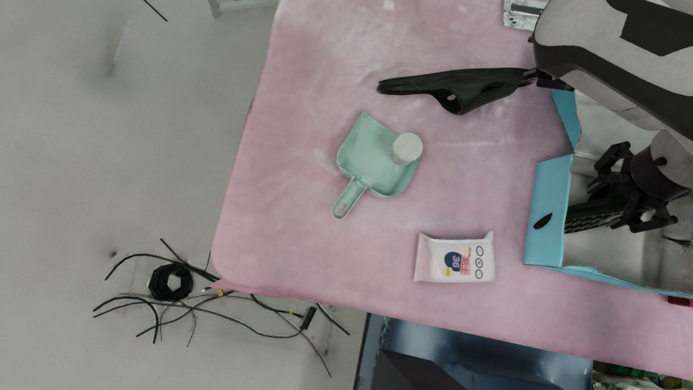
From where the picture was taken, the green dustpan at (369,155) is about 73.2 centimetres away.
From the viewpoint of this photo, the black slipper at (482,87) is 67.5 centimetres away.
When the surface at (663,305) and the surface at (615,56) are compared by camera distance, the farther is the surface at (663,305).
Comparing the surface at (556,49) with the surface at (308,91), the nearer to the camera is the surface at (556,49).
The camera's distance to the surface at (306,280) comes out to 69.3 centimetres.
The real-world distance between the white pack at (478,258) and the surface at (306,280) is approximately 29.8 centimetres.
